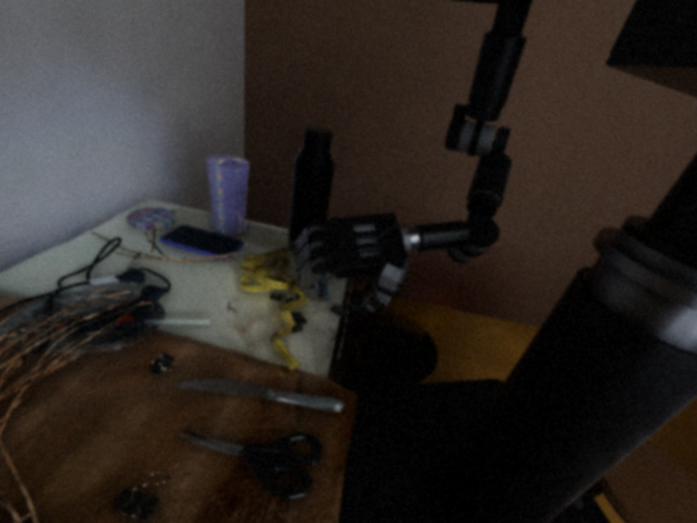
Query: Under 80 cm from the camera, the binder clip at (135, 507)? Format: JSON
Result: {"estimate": true}
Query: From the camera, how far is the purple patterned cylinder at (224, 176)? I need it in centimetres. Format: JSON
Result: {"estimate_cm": 69.3}
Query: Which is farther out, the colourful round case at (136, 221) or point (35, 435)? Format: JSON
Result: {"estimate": "colourful round case at (136, 221)"}
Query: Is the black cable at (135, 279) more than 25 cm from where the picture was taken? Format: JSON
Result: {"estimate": true}
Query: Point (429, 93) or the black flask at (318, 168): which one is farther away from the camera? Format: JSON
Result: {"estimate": "point (429, 93)"}
